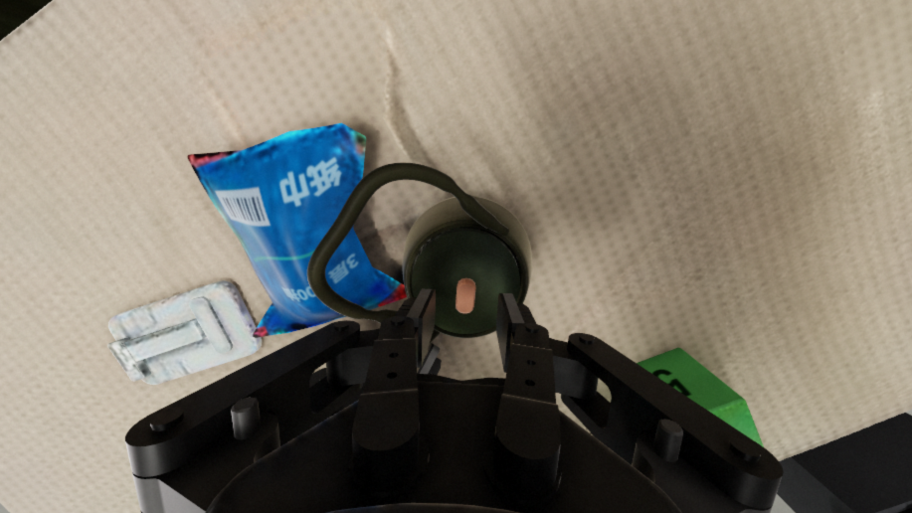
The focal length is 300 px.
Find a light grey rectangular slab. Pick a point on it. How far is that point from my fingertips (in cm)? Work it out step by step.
Where the fingertips would meet: pixel (466, 315), depth ≈ 15.3 cm
Light grey rectangular slab: pixel (212, 328), depth ≈ 24.6 cm
Ahead = object depth − fingertip depth = 24.6 − 15.3 = 9.3 cm
Right of the fingertips ≈ -20.7 cm
Down from the fingertips ≈ 3.2 cm
Total distance = √(ahead² + right² + down²) = √(9.3² + (-20.7)² + 3.2²) = 22.9 cm
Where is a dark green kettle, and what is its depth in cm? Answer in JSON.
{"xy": [478, 209], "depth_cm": 16.1}
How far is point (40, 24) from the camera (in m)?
0.209
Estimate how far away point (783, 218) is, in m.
0.237
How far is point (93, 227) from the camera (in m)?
0.240
